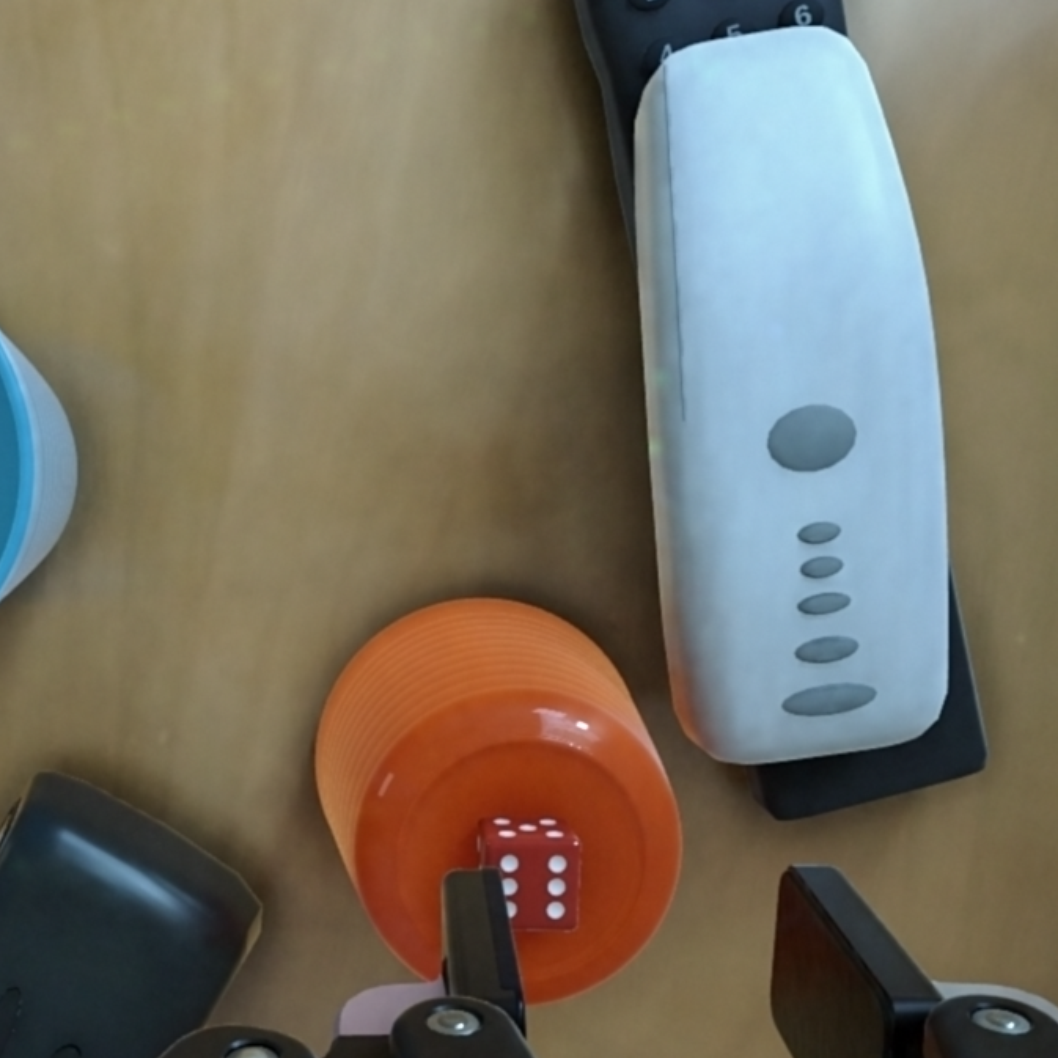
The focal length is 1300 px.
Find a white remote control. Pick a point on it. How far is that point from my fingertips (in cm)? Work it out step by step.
Where the fingertips would meet: pixel (633, 937), depth ≈ 16.6 cm
White remote control: pixel (821, 407), depth ≈ 23.3 cm
Ahead = object depth − fingertip depth = 23.3 − 16.6 = 6.7 cm
Right of the fingertips ≈ 4.8 cm
Down from the fingertips ≈ -8.4 cm
Total distance = √(ahead² + right² + down²) = √(6.7² + 4.8² + (-8.4)²) = 11.8 cm
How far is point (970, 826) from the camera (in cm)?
30.9
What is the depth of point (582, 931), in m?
0.226
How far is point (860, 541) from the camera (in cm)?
23.8
